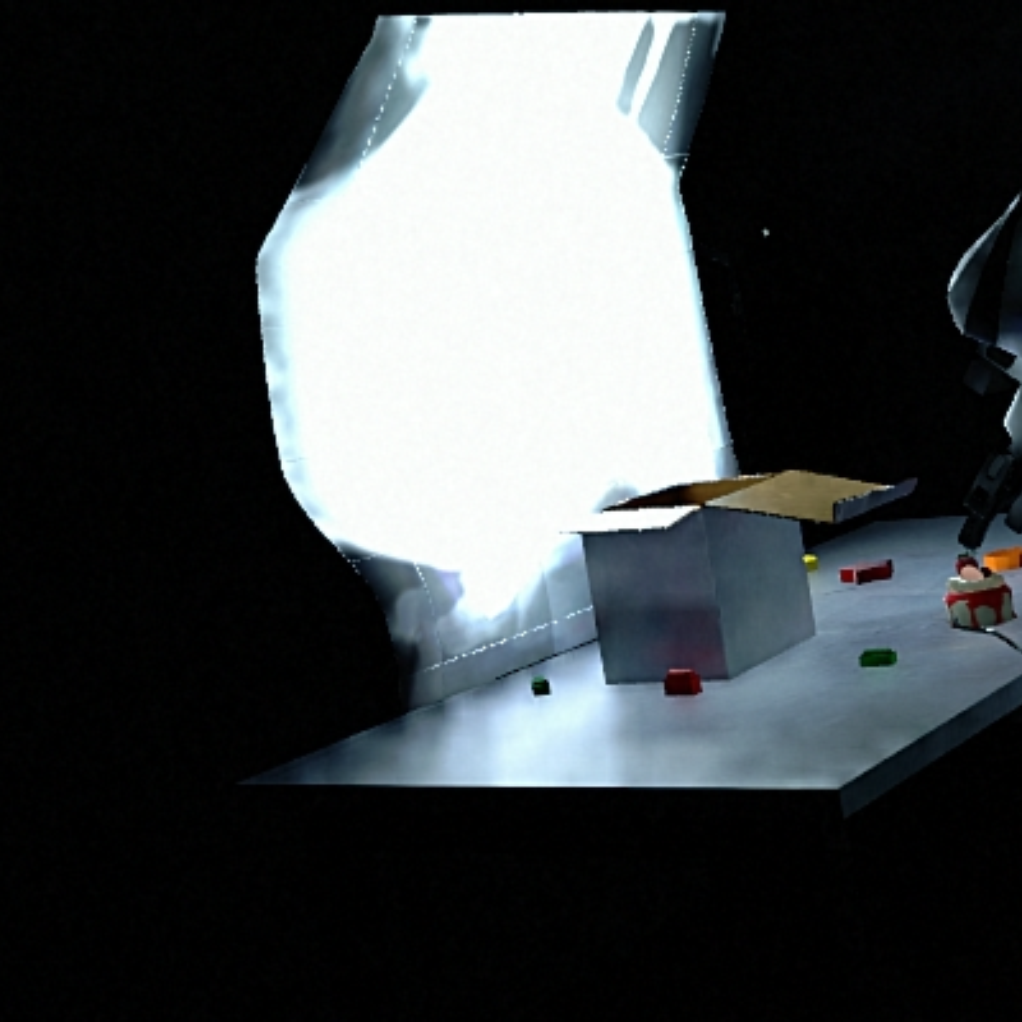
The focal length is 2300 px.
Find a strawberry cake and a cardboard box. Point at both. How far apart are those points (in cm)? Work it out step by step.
Strawberry cake: pixel (977, 604), depth: about 221.1 cm
Cardboard box: pixel (709, 594), depth: about 214.5 cm
Difference in the image plane: about 25.9 cm
Depth difference = 221.1 - 214.5 = 6.6 cm
Total distance = sqrt(difference in the image plane^2 + depth difference^2) = sqrt(25.9^2 + 6.6^2) = 26.7 cm
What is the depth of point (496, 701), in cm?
223.2
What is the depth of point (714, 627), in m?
2.149
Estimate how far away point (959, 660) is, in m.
2.084
